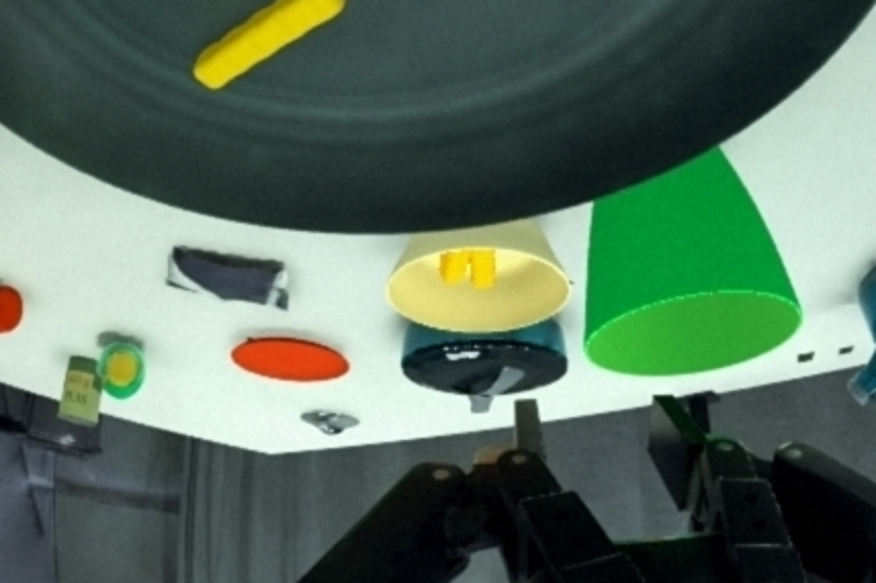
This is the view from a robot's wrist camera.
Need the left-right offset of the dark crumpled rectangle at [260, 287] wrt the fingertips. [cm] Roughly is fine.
left: 17 cm
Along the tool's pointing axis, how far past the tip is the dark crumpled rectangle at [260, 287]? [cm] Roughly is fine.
~12 cm
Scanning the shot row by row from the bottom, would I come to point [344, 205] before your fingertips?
no
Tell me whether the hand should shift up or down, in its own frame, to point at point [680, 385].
down
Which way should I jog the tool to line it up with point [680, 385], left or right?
right
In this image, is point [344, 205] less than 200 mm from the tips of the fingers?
yes
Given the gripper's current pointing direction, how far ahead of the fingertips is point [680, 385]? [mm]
~318 mm
